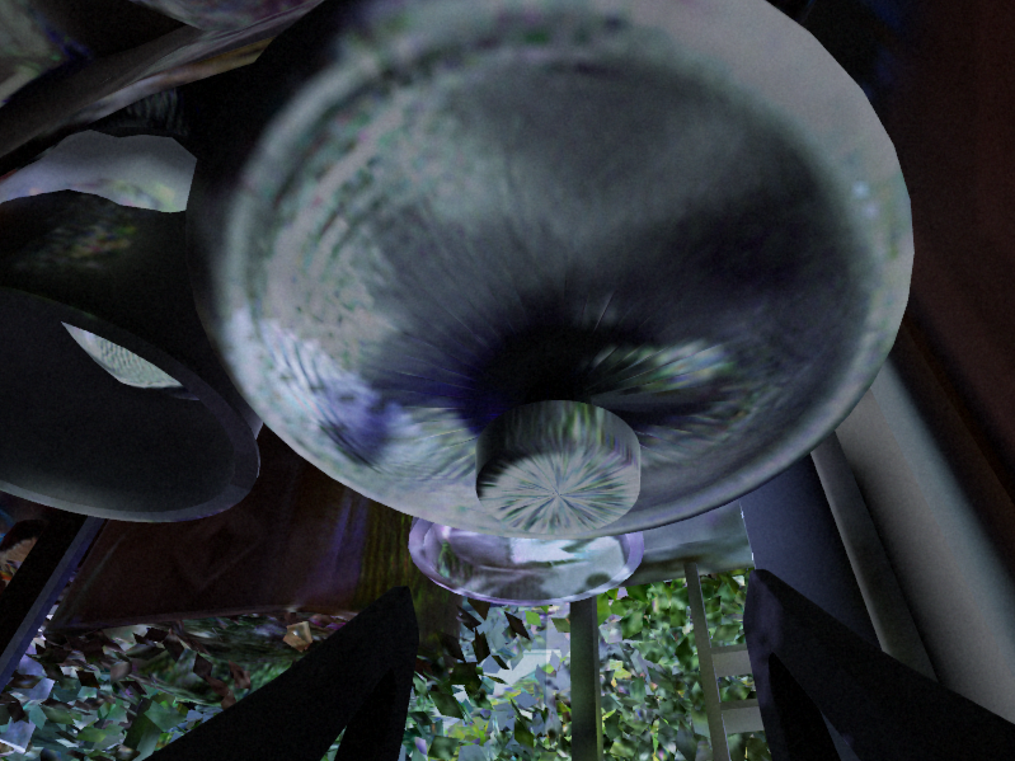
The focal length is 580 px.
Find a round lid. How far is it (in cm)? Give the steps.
Position in the image: (438, 306)
Edges: (185, 238), (913, 238)
Size in the image = 913 - 185 = 728 px
Real size ≈ 16.6 cm
Distance = focal length · real size / size in the image = 580 · 16.6 / 728 = 13.2 cm
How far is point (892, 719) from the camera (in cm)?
6.1
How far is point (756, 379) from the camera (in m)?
0.15
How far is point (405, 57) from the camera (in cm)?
10.5
